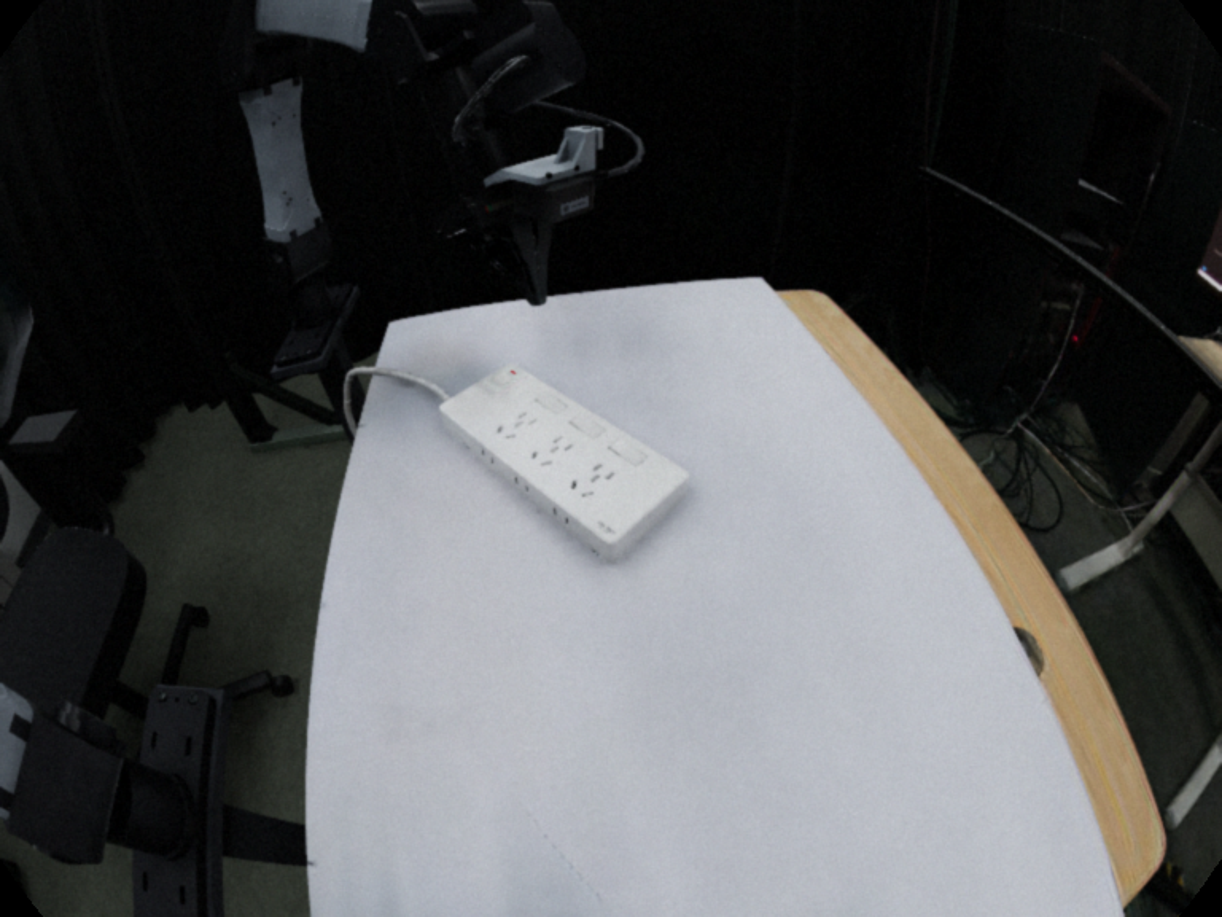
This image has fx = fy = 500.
### What's the grasp width for the white power strip near x=538, y=460 in centimeters? No need to be exact. Spell it out.
nine centimetres

### So how far is the white power cord near x=441, y=394 from the white power strip near x=538, y=460 in centimeters? No need to be exact. Spell it out.
fourteen centimetres

### Estimate the camera's range to the white power strip near x=538, y=460. (Unit: centimeters) No need to be exact. Spell it out.
thirty-eight centimetres

